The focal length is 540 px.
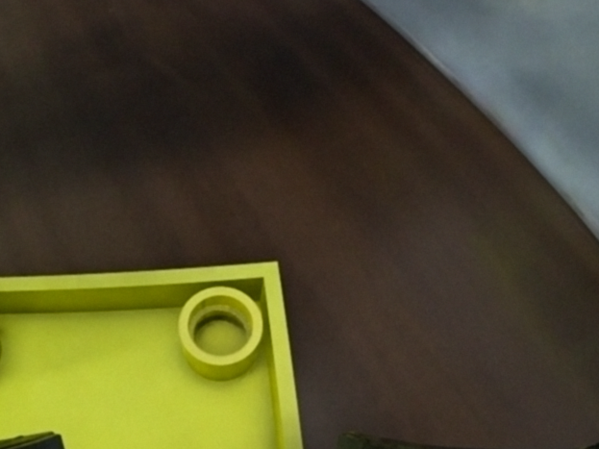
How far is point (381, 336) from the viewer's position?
0.239 metres

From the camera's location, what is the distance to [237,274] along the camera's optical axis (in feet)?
0.699

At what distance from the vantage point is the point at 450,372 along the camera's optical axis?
23.4cm

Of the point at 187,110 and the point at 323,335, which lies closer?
the point at 323,335

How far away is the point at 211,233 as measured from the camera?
25.6 centimetres

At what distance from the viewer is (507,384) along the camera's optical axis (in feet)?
0.765

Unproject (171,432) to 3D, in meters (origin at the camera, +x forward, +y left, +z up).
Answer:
(0.201, 0.048, -0.084)

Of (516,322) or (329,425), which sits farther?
(516,322)

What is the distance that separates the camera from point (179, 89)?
301 millimetres

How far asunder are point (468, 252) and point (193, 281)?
0.460ft

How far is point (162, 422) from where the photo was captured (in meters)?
0.203

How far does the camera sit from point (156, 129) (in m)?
0.284

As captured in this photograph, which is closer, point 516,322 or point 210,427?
point 210,427

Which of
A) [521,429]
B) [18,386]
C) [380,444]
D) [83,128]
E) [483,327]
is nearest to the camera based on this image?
[380,444]

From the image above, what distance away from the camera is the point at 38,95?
11.34 inches

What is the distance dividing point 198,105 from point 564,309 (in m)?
0.228

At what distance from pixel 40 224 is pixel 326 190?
0.477ft

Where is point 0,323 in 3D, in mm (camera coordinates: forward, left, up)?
(212, 131, -47)

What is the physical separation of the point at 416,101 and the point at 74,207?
20.6 cm

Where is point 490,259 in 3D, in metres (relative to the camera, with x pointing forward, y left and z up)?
(0.266, -0.098, -0.019)

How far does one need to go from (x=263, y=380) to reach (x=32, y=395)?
0.097m

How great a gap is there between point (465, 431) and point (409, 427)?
0.027 m

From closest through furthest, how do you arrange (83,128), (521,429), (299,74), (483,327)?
(521,429) < (483,327) < (83,128) < (299,74)
